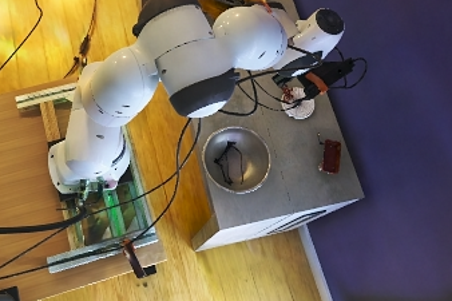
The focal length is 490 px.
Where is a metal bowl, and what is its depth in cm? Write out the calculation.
Position in the image: (254, 146)
Edges: (202, 159), (271, 159)
Apparent size = 271 - 202 = 69 px
True size ≈ 19.8 cm
Distance from the camera = focal length * true size / apparent size = 490 * 19.8 / 69 = 140.6 cm
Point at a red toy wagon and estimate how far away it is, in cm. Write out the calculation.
Position in the image: (326, 165)
Edges: (328, 139), (328, 172)
Apparent size = 172 - 139 = 33 px
True size ≈ 10.1 cm
Distance from the camera = focal length * true size / apparent size = 490 * 10.1 / 33 = 150.0 cm
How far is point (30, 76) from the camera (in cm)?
235.2
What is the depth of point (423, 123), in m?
1.152
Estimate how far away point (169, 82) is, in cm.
78.2
